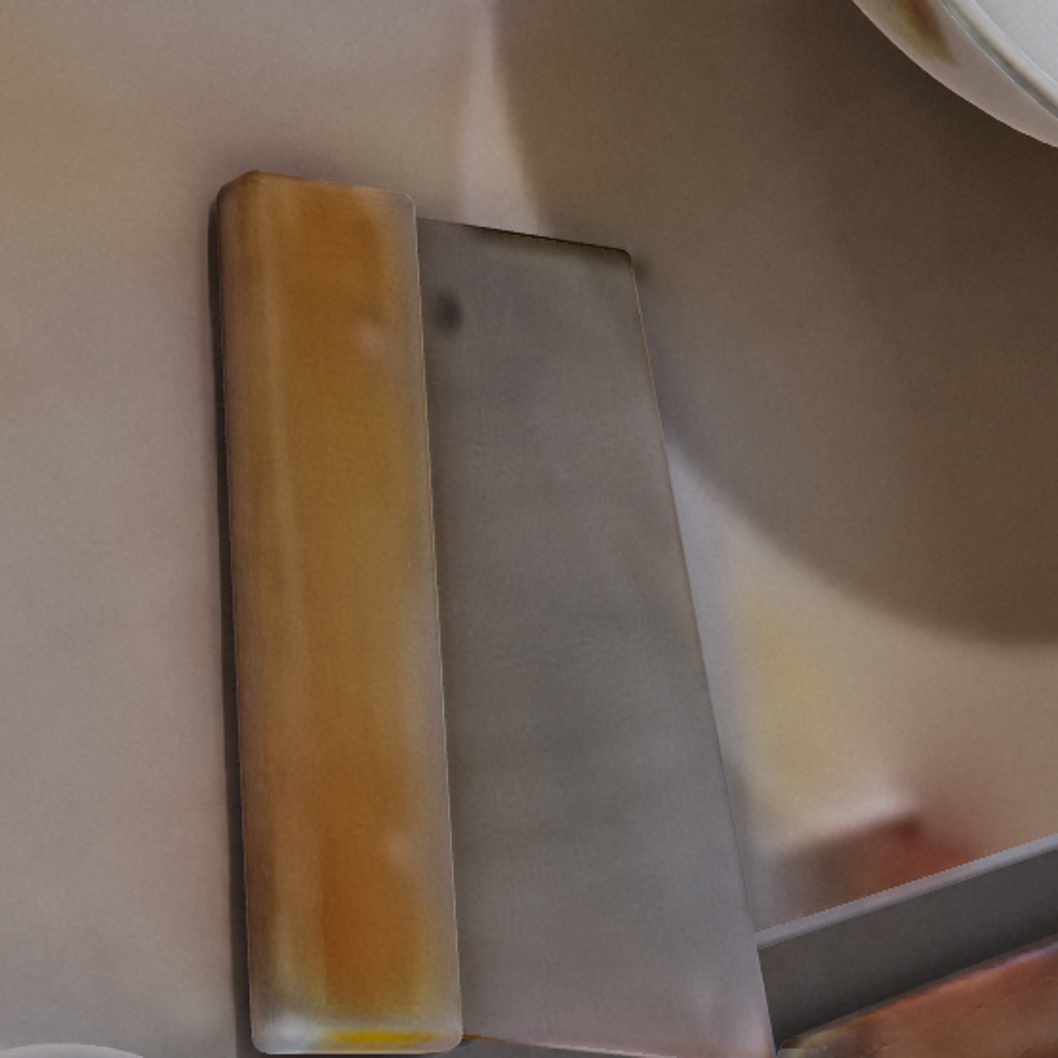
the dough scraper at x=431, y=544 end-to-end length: 14 centimeters
